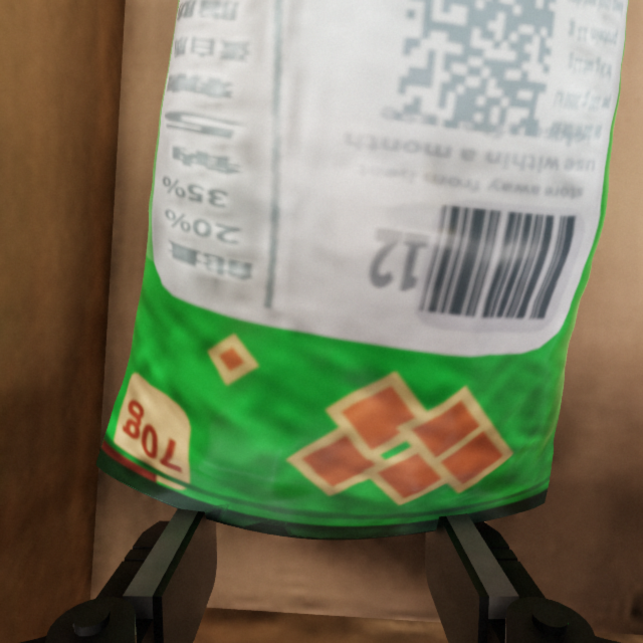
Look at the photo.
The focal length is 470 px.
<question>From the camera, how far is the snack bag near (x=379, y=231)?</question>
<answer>79 millimetres</answer>
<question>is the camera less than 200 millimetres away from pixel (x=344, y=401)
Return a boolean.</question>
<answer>True</answer>
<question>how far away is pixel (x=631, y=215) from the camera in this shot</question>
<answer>153 millimetres</answer>
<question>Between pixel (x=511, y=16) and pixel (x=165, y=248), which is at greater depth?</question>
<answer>Pixel (x=165, y=248)</answer>
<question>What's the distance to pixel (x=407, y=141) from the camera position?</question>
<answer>77 millimetres</answer>
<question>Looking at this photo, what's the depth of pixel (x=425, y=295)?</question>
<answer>80 millimetres</answer>
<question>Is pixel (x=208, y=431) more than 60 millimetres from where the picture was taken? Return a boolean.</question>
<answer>True</answer>
